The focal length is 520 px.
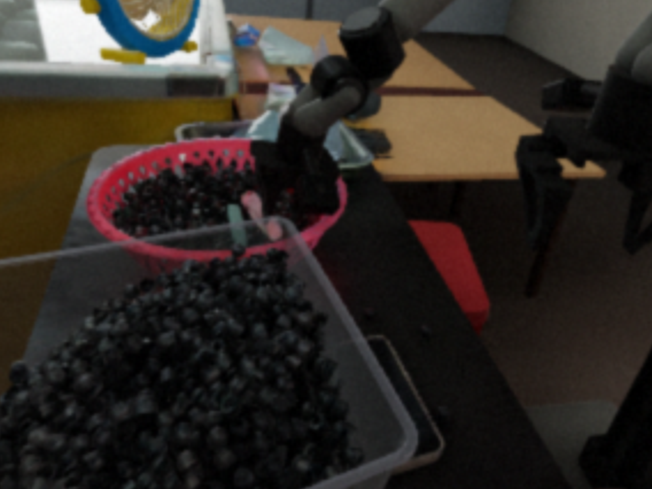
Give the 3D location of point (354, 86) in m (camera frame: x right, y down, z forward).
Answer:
(0.035, -0.178, 0.582)

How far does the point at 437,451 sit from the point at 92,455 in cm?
28.1

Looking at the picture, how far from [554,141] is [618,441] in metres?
0.854

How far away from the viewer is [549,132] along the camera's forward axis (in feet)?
1.227

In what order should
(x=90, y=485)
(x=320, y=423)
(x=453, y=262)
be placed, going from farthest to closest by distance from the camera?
1. (x=453, y=262)
2. (x=320, y=423)
3. (x=90, y=485)

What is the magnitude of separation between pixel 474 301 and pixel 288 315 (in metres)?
0.715

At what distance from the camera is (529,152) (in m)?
0.374

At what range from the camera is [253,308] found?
0.455 metres

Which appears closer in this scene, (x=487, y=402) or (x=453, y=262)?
(x=487, y=402)

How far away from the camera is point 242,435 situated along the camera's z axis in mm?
381

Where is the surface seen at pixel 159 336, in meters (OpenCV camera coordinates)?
(-0.133, 0.074, 0.453)

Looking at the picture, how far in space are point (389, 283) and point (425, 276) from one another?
0.183 feet

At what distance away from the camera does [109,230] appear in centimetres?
59.3

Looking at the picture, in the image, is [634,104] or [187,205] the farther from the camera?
[187,205]

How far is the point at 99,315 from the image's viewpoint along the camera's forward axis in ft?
1.627

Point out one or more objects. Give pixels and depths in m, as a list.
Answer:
- pink basket (111, 177): 0.704 m

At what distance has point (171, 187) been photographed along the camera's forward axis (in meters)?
0.756

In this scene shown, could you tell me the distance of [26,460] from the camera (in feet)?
1.279
